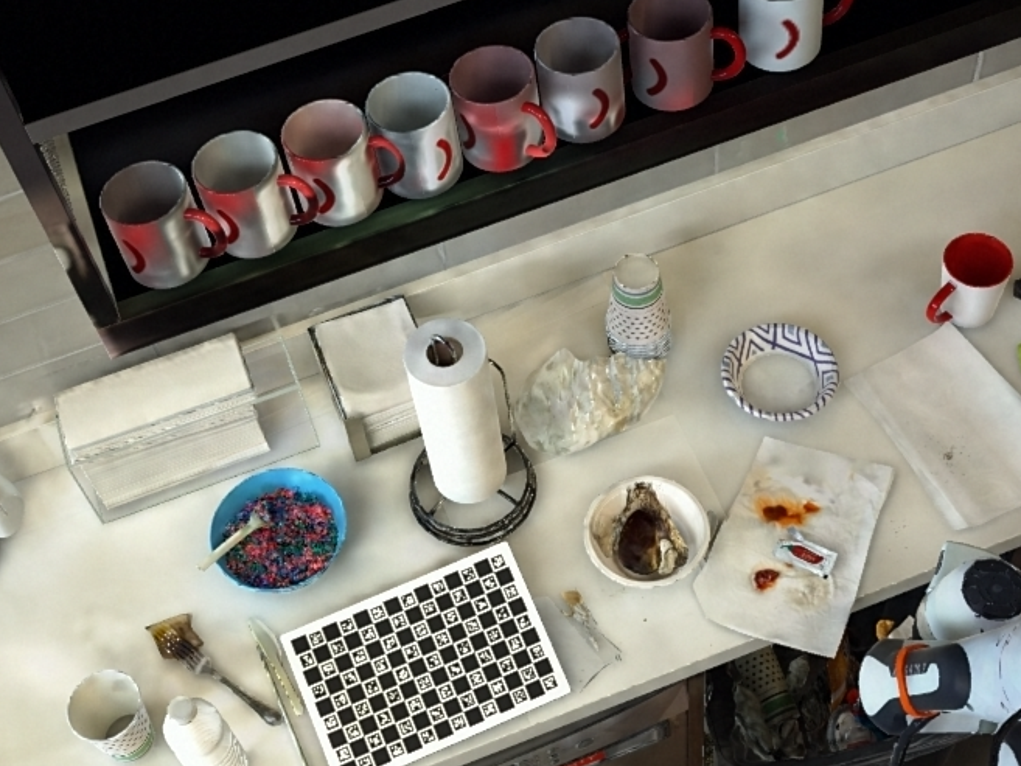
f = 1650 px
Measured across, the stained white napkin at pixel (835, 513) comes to 0.2 metres.
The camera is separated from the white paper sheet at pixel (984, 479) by 2.1 metres.
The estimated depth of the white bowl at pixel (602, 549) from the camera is 2.1 metres.
